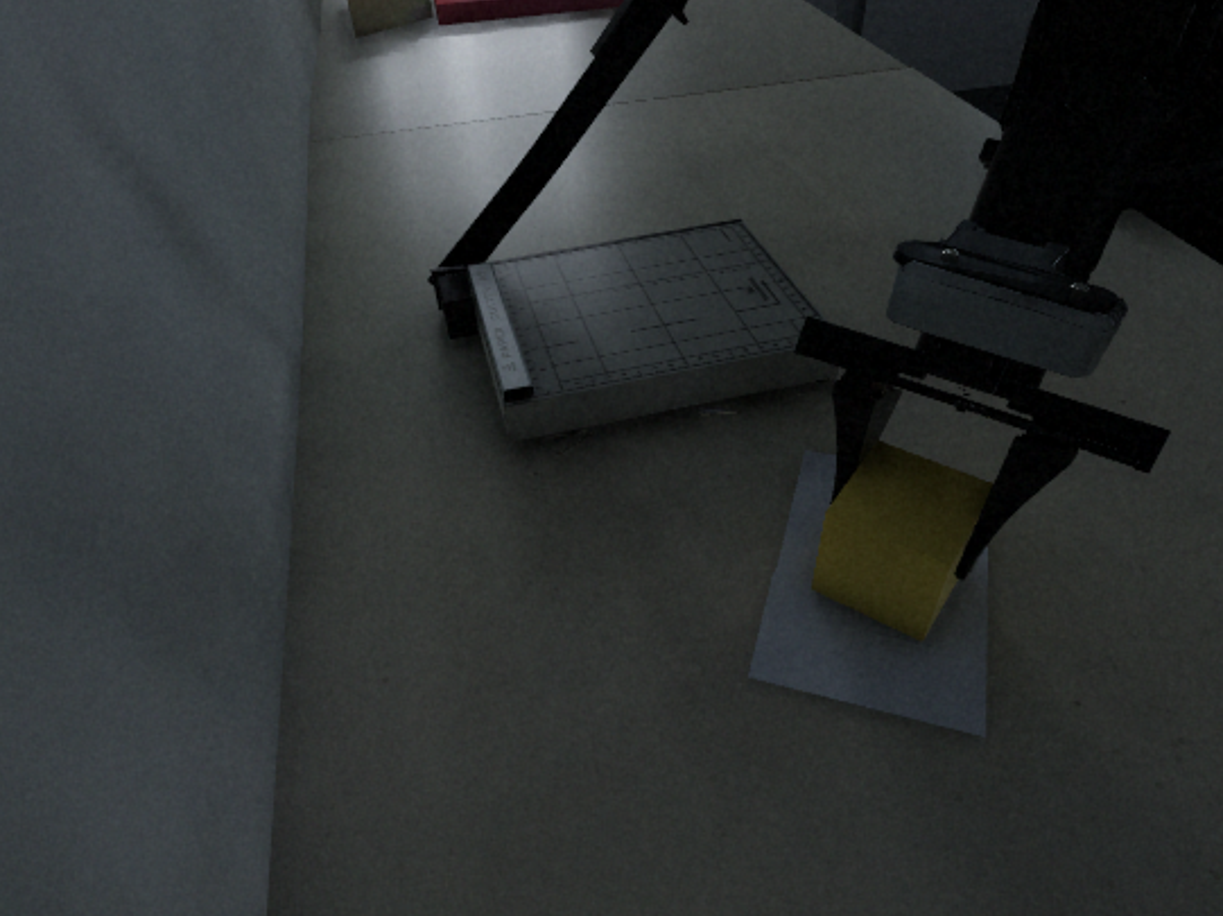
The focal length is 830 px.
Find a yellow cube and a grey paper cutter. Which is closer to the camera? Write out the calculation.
Yellow cube: at (898, 546), depth ≈ 37.1 cm
Grey paper cutter: at (690, 299), depth ≈ 57.2 cm
Compare the depths: 37.1 < 57.2
Closer: yellow cube
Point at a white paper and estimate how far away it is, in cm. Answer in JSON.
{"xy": [851, 666], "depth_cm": 39.5}
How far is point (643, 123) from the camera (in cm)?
89.9
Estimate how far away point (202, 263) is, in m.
0.464
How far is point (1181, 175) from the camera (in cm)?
69.3
